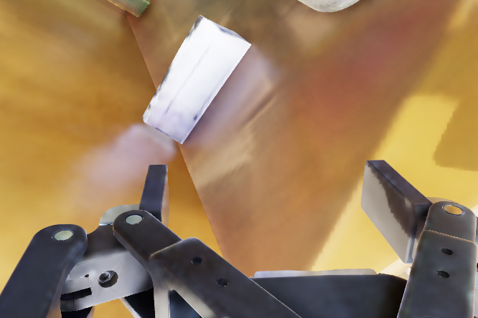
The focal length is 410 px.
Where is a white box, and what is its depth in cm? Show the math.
Location: (197, 87)
Opposite edges: (163, 133), (226, 28)
Size in the image = sqrt((226 - 163)^2 + (133 - 28)^2) = 122 px
Physical size: about 9.0 cm
Distance from the camera = focal length * physical size / size in the image = 410 * 9.0 / 122 = 30.2 cm
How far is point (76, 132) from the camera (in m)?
0.246
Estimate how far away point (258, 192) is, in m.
0.250
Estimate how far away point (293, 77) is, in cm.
25.9
